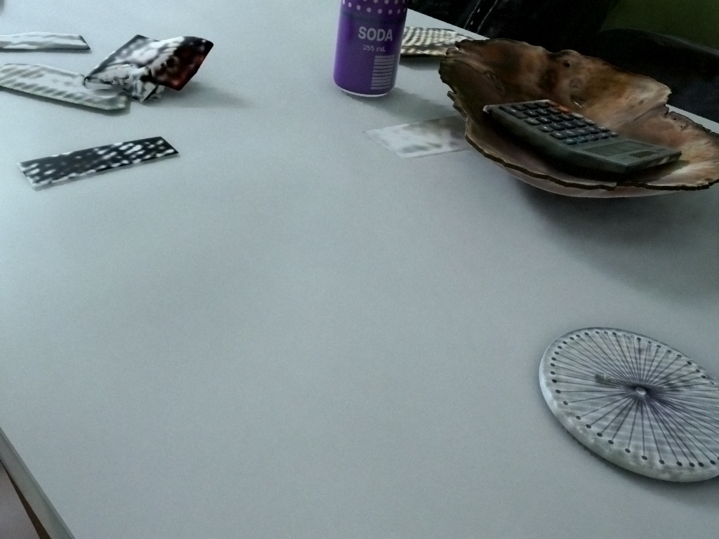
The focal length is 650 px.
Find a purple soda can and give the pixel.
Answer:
(373,65)

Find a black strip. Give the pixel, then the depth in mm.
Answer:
(137,153), 498 mm

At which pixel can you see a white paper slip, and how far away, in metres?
(440,132), 0.607 metres

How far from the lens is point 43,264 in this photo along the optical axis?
37.8 centimetres

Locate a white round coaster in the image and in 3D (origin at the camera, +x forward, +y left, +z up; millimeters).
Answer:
(680, 435), at (318, -157, -81)

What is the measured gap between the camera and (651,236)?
498 millimetres

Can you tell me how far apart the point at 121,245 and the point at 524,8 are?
87.1 centimetres

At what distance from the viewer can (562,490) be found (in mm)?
293

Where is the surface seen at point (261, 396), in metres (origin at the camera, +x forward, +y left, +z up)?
(0.316, 0.048, -0.062)

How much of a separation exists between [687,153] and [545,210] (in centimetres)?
15.6

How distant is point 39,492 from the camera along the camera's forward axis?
0.26 meters

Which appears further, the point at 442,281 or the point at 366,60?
the point at 366,60

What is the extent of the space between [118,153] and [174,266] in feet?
0.50

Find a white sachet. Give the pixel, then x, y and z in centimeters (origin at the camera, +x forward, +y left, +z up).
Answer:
(8, 41), at (65.5, 35.3, 22.9)

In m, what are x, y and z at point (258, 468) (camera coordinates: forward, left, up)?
(0.282, 0.044, -0.086)

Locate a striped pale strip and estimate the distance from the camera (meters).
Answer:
[31,77], 0.585 meters

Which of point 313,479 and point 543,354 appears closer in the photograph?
point 313,479

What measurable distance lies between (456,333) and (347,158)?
0.728 ft

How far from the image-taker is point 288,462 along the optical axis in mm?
287

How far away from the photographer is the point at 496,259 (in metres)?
0.44

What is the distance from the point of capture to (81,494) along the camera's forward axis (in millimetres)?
262

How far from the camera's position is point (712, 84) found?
3.472ft

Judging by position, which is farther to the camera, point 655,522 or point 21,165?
point 21,165
